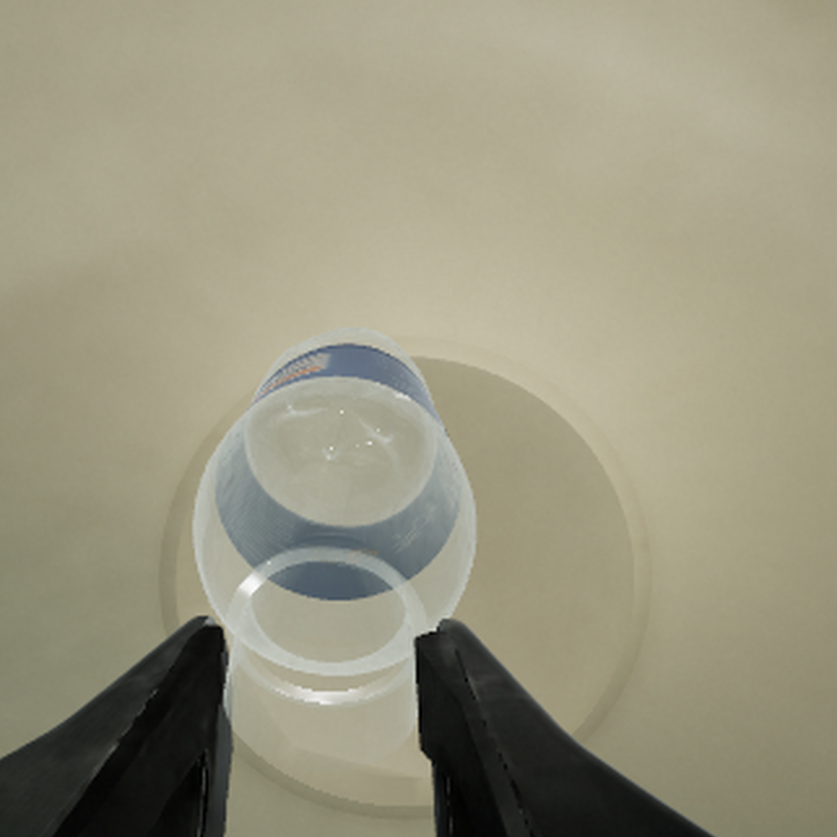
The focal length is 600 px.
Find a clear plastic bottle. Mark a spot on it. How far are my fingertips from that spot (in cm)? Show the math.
Where the fingertips would meet: pixel (324, 656), depth ~ 8.4 cm
Clear plastic bottle: pixel (360, 466), depth ~ 9.7 cm
Ahead = object depth - fingertip depth = 9.7 - 8.4 = 1.3 cm
Right of the fingertips ~ 0.5 cm
Down from the fingertips ~ -2.8 cm
Distance = sqrt(ahead**2 + right**2 + down**2) = sqrt(1.3**2 + 0.5**2 + (-2.8)**2) = 3.1 cm
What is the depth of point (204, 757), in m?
0.07
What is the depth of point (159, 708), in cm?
5.3
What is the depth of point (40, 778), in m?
0.04
